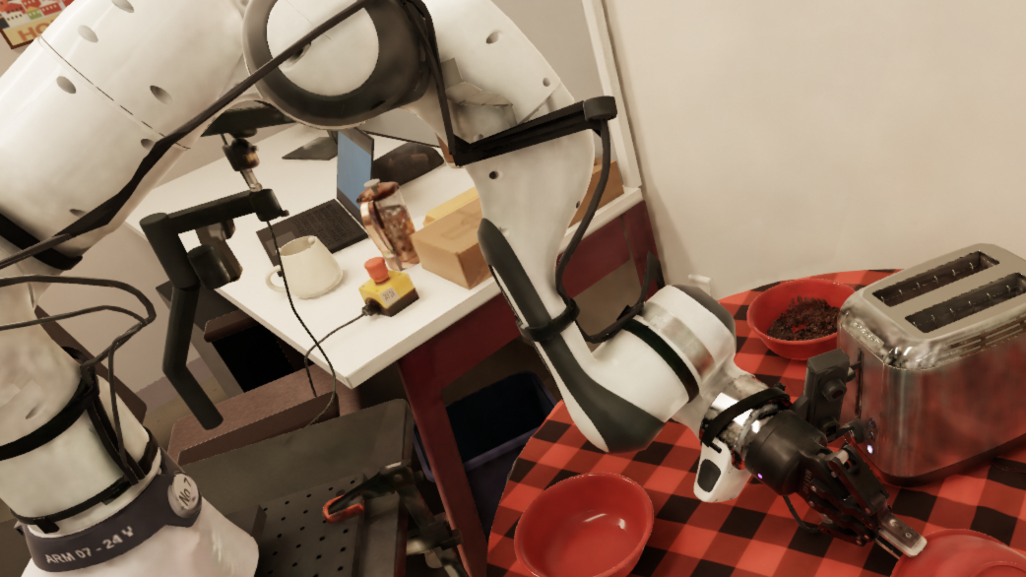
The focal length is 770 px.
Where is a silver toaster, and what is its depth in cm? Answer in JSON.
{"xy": [938, 410], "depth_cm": 79.2}
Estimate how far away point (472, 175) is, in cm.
64.3
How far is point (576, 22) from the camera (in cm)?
155.3
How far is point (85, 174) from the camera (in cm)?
51.7
